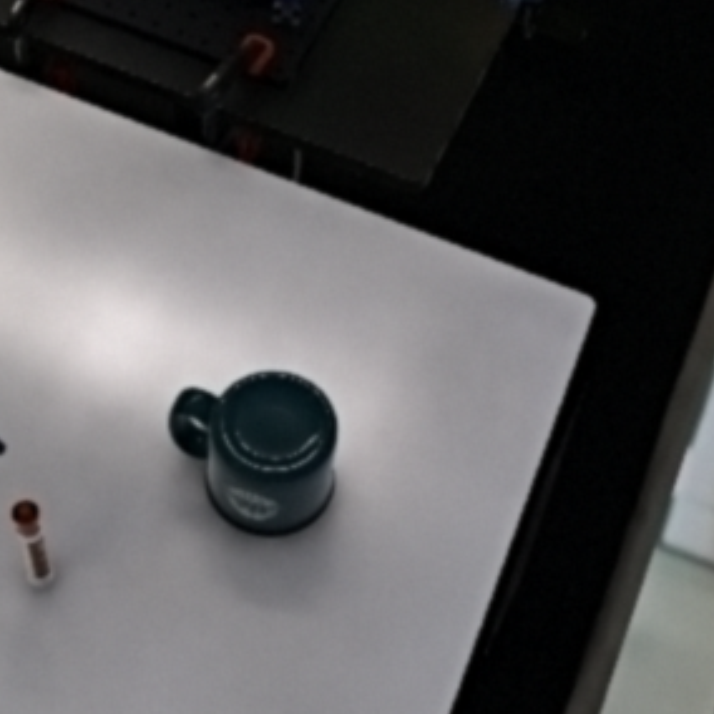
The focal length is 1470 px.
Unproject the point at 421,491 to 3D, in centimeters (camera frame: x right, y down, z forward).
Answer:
(5.2, 10.8, 118.1)

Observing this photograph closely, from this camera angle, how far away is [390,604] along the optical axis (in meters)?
1.127

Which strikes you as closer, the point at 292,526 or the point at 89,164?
the point at 292,526

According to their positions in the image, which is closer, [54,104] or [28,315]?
[28,315]

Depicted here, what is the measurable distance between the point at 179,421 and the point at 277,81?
1.274ft

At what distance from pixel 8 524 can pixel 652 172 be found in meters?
1.612

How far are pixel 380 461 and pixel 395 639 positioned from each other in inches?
6.02

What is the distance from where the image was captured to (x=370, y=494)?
1176 millimetres

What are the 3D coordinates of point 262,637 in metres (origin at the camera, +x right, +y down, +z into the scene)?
(-0.071, 0.212, 1.104)

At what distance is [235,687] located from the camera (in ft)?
3.548

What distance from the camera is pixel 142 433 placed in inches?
46.69

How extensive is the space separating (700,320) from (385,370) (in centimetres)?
102.8

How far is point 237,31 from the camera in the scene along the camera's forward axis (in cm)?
139.0

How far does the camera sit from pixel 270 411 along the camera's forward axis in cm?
110.4

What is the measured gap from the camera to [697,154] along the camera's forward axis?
2.511 metres

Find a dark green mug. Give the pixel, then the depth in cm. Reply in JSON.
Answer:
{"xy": [265, 418], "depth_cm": 110.0}

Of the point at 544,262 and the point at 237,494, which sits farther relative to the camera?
the point at 544,262

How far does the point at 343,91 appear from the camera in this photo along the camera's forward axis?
138.0 centimetres
